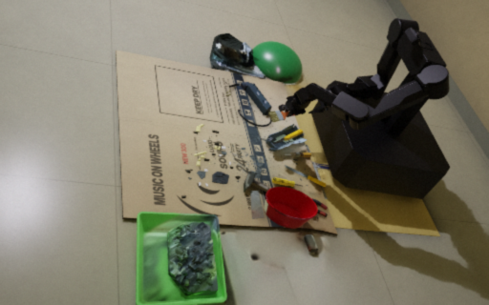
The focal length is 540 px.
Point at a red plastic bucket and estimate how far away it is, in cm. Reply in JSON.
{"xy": [298, 213], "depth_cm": 250.5}
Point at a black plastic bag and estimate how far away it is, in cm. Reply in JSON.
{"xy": [234, 52], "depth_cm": 323.9}
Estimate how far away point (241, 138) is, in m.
2.725
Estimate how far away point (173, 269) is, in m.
2.032
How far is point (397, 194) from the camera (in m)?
2.847
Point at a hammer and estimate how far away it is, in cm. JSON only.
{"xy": [247, 182], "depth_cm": 247.6}
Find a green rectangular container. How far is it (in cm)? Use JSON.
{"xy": [180, 274], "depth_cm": 202.1}
